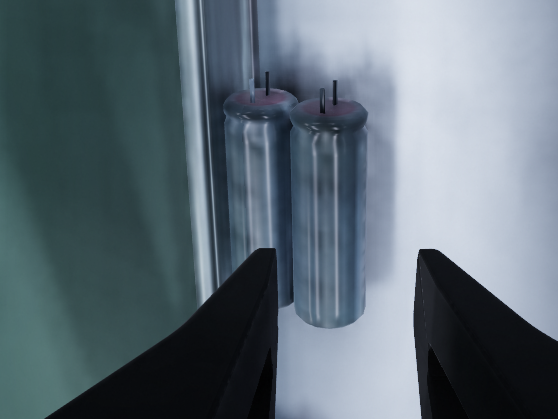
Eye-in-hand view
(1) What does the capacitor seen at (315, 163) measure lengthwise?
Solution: approximately 42 mm
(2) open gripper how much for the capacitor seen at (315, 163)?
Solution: approximately 13 mm
